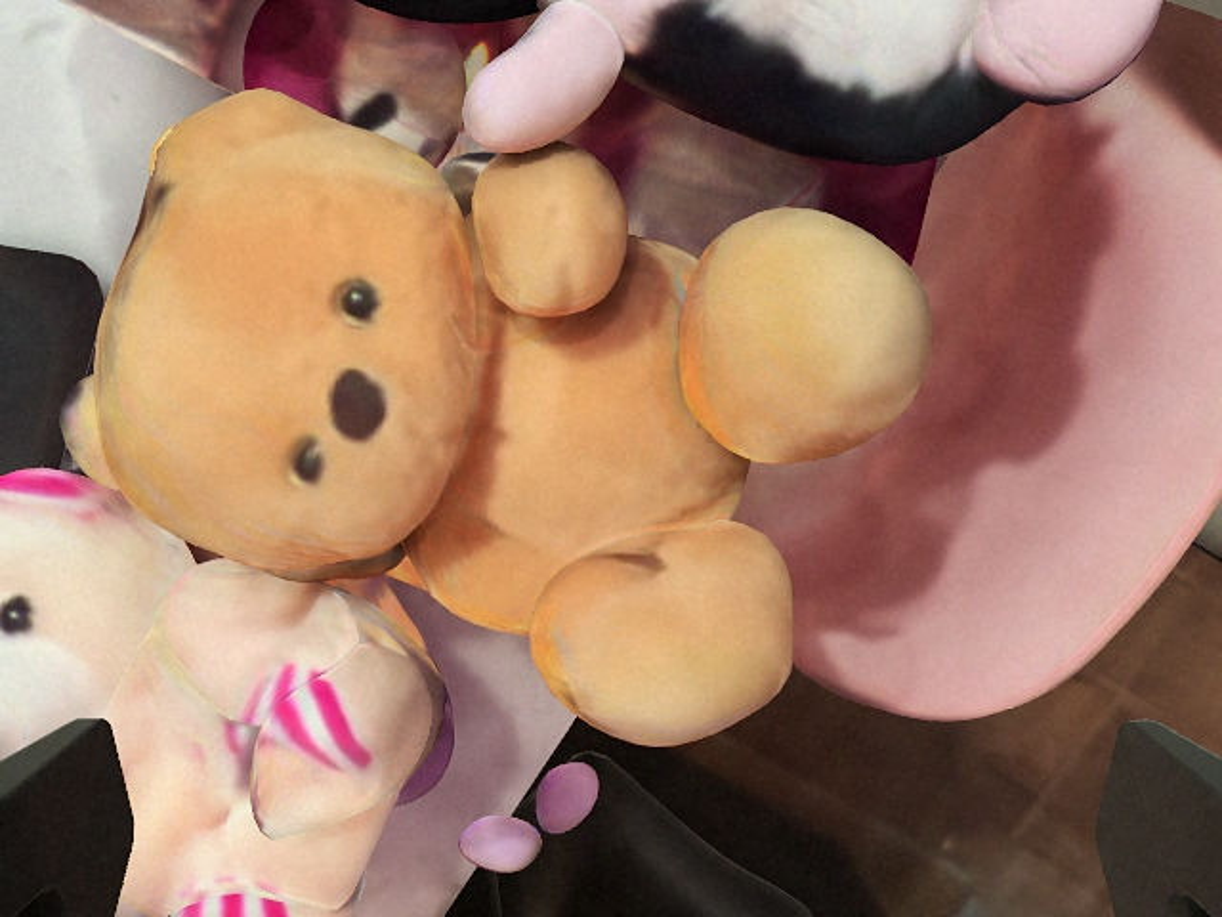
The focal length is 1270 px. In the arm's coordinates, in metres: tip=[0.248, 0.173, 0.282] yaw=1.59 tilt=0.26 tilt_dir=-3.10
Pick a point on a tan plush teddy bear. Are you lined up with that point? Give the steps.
Tan plush teddy bear: at (260, 341)
Spot straight below the gripper: (619, 353)
Offset right in the picture ≈ -0.094 m
Offset up in the picture ≈ 0.007 m
Picture right, in the arm's axes = (cos(yaw), sin(yaw)) = (cos(1.59), sin(1.59)) = (-0.019, 1.000)
Picture up, in the arm's axes = (-sin(yaw), cos(yaw)) = (-1.000, -0.019)
Move = offset right * picture right + offset up * picture up = -0.094 * (-0.019, 1.000) + 0.007 * (-1.000, -0.019) = (-0.005, -0.094) m
Target = tip + move = (0.248, 0.173) + (-0.005, -0.094) = (0.243, 0.079) m
Distance to move = sqrt((-0.005)^2 + (-0.094)^2) = 0.094 m
Lined up (within 0.02 m)? 0.094 >= 0.02, so no
